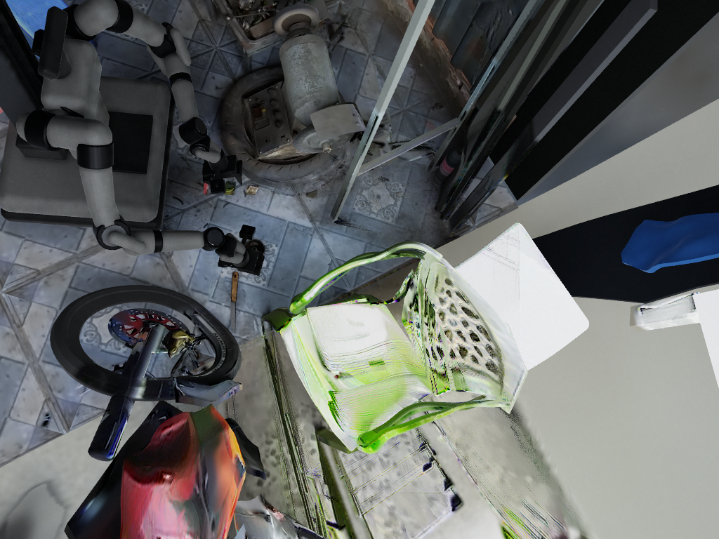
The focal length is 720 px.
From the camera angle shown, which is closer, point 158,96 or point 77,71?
point 77,71

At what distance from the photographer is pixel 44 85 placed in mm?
1804

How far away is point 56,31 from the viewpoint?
1.693m

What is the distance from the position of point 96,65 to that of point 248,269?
71.9cm

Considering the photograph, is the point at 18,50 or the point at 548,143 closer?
the point at 18,50

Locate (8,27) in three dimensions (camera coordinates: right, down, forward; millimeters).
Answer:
(-806, -554, 1640)

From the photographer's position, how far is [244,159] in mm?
2410

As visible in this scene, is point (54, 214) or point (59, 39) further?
point (54, 214)

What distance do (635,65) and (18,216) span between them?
1834 mm

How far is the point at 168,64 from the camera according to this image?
209.0 cm

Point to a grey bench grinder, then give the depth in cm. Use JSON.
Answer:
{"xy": [295, 100], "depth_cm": 213.4}

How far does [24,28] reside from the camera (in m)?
2.344

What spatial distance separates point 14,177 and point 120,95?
0.411 meters

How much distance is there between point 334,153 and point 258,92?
12.94 inches

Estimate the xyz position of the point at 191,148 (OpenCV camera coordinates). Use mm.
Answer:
(-495, -357, 2106)

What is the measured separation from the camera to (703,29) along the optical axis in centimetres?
157.3

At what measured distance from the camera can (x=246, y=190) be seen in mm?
2444

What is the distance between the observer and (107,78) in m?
2.289
